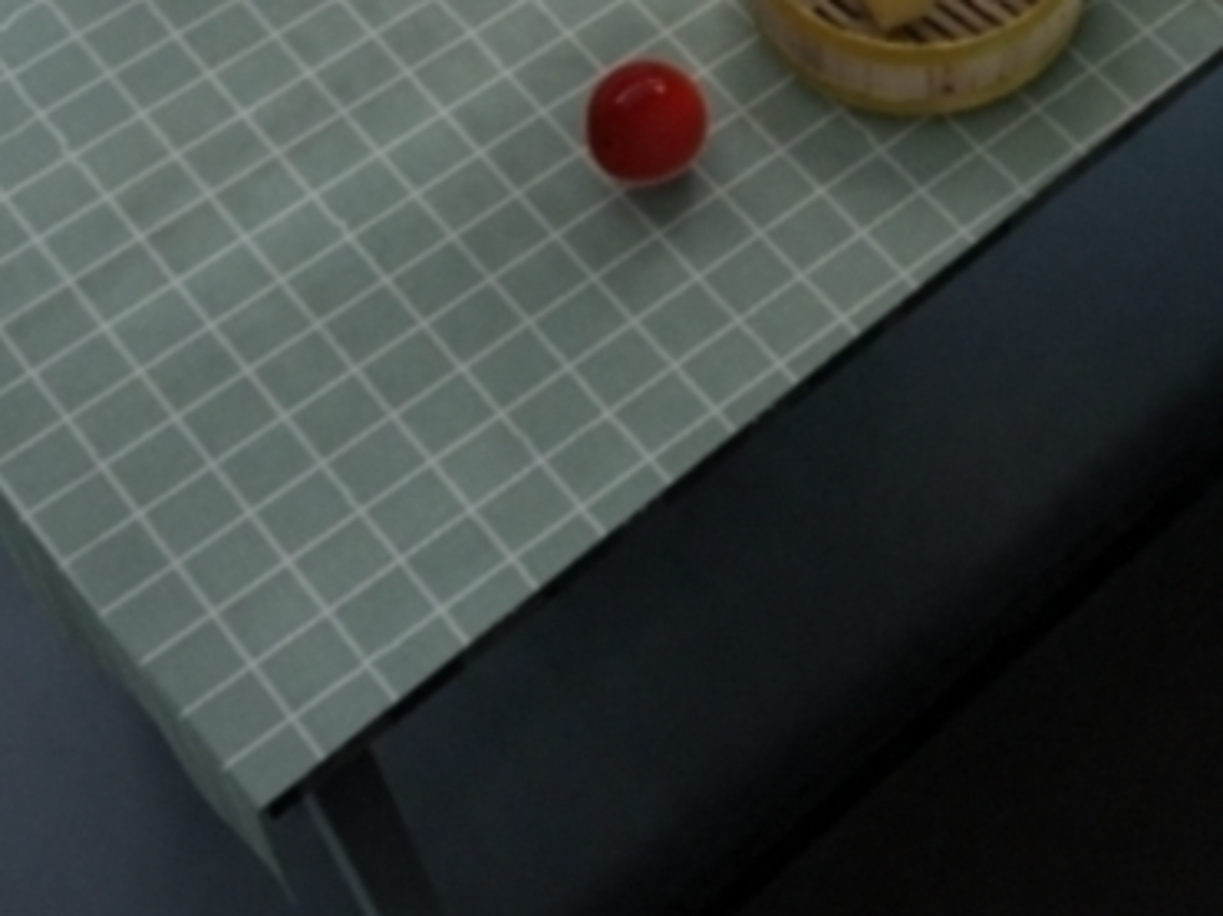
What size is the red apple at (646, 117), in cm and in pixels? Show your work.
Physical size ≈ 7.4 cm
Endpoints: (646, 60), (646, 184)
Size in pixels = 184 - 60 = 124 px
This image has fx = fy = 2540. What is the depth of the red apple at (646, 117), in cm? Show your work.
Depth = focal length × physical size / size in pixels = 2540 × 7.4 / 124 = 151.6 cm
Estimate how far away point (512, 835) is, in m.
2.080
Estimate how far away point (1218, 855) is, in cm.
209.2
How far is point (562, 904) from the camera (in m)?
2.050
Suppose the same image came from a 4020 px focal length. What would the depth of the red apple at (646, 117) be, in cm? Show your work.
Depth = focal length × physical size / size in pixels = 4020 × 7.4 / 124 = 239.9 cm
